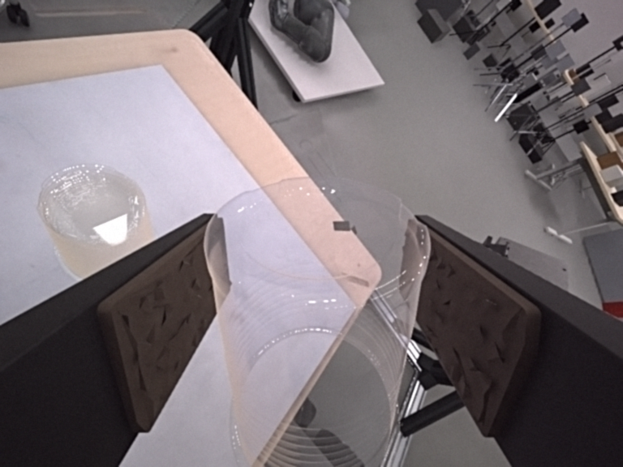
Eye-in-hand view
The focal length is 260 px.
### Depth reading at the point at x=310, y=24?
154.3 cm

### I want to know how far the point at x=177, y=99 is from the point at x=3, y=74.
18.3 cm

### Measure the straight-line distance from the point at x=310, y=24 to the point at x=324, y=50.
28.6 cm

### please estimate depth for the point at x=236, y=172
40.9 cm

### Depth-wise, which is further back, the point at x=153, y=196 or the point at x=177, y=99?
The point at x=177, y=99

